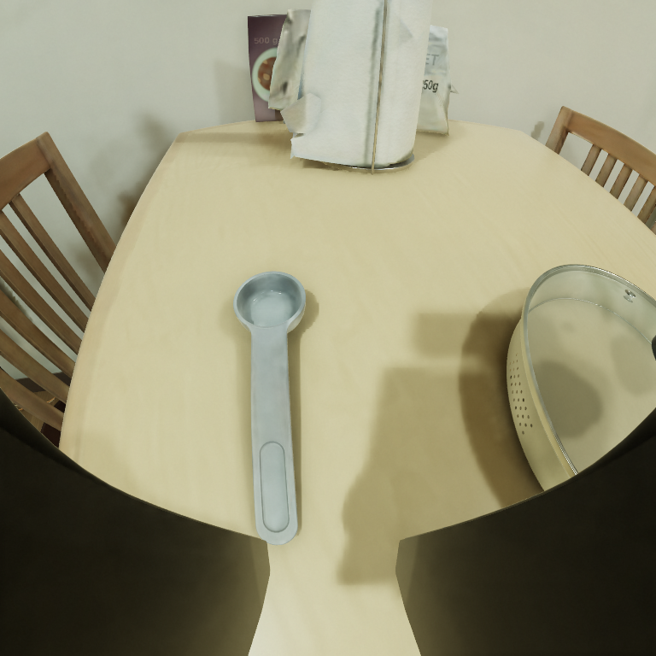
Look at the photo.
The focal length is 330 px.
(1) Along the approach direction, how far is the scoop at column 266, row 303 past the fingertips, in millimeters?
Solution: 137 millimetres
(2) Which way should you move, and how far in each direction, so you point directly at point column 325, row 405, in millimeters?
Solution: Left 2 millimetres and up 12 millimetres
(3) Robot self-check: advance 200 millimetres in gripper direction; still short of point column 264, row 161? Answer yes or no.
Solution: Yes
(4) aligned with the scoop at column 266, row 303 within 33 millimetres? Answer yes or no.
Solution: No
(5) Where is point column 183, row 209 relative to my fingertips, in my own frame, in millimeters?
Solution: Left 145 millimetres, up 163 millimetres and forward 229 millimetres
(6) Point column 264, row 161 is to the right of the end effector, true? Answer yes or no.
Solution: No
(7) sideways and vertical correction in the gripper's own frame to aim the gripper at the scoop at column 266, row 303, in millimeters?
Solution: Left 39 millimetres and up 65 millimetres
